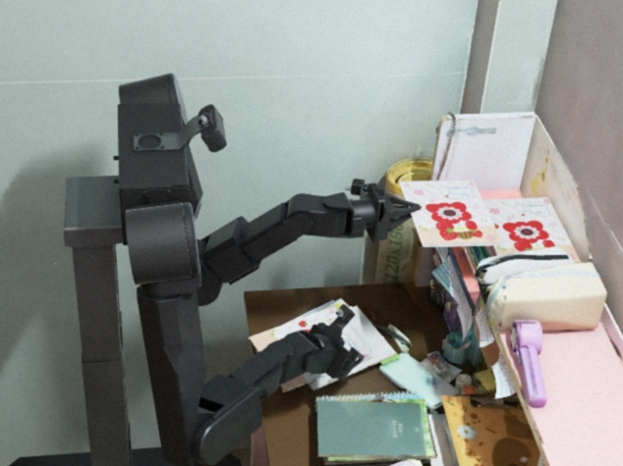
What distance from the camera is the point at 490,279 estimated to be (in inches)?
81.30

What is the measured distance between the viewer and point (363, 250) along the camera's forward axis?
2753 mm

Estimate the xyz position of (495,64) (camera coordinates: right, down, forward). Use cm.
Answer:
(38.3, -35.2, 232.3)

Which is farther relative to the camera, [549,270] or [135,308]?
[135,308]

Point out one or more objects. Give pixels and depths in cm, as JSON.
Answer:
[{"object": "red flower notebook", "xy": [456, 210], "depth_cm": 220.4}, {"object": "dark green notebook", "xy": [348, 431], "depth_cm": 219.2}, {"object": "green patterned notebook", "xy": [430, 446], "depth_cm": 218.3}, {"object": "beige pencil case", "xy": [521, 297], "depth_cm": 197.8}, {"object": "purple handheld fan", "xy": [528, 339], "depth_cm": 196.0}, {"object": "thin white notebook", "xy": [363, 325], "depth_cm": 245.7}]

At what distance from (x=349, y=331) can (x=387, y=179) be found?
0.357 m

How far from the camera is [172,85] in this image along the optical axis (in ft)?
6.677

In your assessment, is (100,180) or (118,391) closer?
(100,180)

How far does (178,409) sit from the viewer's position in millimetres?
1840

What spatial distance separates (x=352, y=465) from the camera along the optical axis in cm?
219.2

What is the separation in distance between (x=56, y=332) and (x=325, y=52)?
0.994 metres

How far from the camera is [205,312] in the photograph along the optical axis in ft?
9.206

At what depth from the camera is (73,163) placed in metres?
2.475

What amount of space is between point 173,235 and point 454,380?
2.989ft

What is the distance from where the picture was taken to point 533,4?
2.247m

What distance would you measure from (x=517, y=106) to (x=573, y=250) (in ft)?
1.252

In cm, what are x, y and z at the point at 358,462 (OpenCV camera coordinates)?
(9.1, 45.0, 218.8)

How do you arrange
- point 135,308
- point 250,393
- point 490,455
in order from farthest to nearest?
1. point 135,308
2. point 490,455
3. point 250,393
